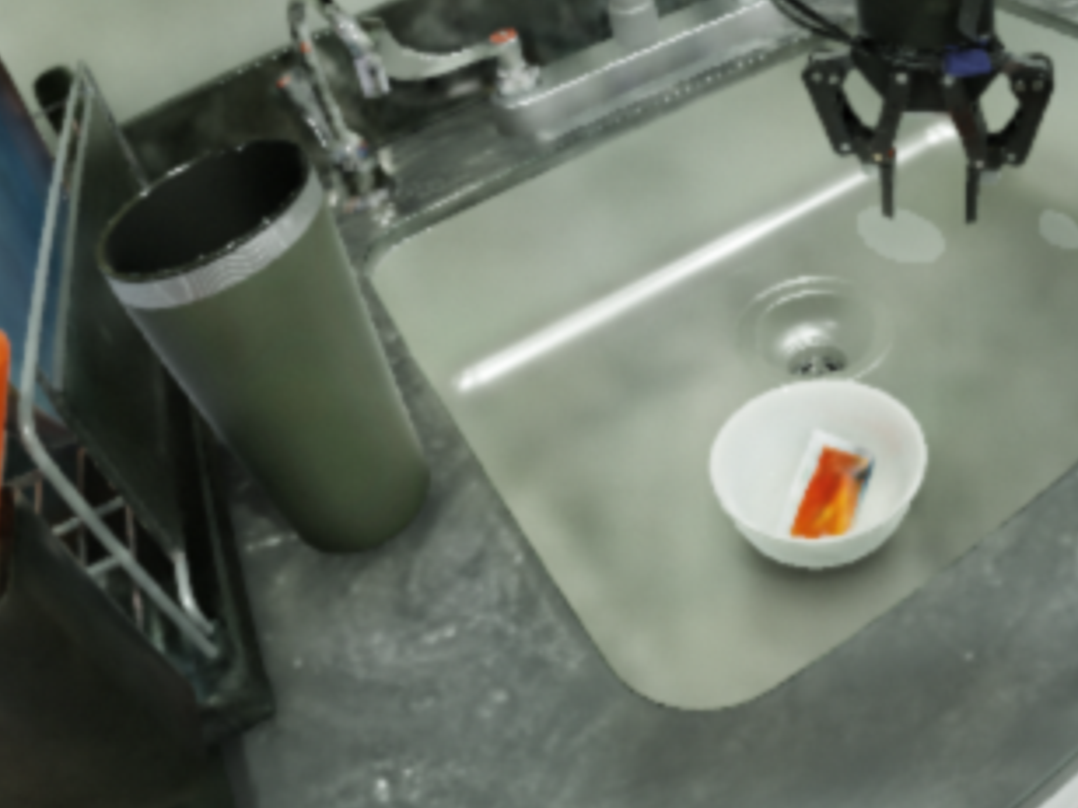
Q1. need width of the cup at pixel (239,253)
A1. The breadth of the cup at pixel (239,253) is about 0.075 m.

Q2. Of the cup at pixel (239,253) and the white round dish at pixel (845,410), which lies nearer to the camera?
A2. Between the cup at pixel (239,253) and the white round dish at pixel (845,410), the one closer to the camera is the cup.

